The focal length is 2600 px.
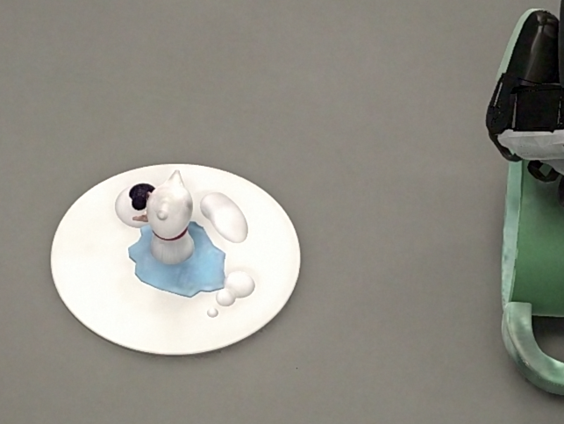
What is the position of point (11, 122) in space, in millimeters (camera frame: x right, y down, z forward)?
(-122, -40, 1176)

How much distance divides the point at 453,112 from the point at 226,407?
0.653ft

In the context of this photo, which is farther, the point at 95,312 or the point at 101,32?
the point at 101,32

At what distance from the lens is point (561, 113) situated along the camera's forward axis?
0.97 m

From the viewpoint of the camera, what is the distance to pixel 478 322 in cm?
110.2

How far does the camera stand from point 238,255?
111.9cm

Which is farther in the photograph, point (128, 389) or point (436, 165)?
point (436, 165)

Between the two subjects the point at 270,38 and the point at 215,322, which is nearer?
the point at 215,322

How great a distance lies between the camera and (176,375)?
3.543 ft

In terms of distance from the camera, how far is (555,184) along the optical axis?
104.7 cm

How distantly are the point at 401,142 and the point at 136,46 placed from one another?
135 millimetres

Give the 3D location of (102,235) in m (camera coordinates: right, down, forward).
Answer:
(-0.078, 0.010, 1.125)

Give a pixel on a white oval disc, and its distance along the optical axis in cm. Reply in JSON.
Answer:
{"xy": [209, 254], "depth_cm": 111.7}

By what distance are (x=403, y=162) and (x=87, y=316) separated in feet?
0.55

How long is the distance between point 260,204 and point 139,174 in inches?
2.22

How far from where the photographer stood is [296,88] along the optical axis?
1194 millimetres

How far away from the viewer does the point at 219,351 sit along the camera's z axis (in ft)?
3.57

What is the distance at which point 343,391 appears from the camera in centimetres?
107.6
